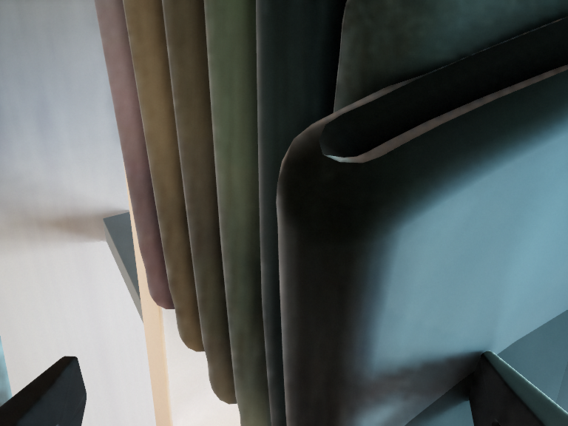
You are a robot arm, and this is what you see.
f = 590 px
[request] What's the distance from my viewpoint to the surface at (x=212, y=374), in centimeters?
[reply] about 17.2 cm
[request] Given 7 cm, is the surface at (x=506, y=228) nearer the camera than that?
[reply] no
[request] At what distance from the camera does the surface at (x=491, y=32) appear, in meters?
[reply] about 0.078 m
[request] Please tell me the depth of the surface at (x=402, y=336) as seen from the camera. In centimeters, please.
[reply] about 8.9 cm
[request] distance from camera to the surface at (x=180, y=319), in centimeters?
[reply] about 17.3 cm
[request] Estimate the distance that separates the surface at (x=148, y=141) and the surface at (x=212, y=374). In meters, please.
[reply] about 0.074 m
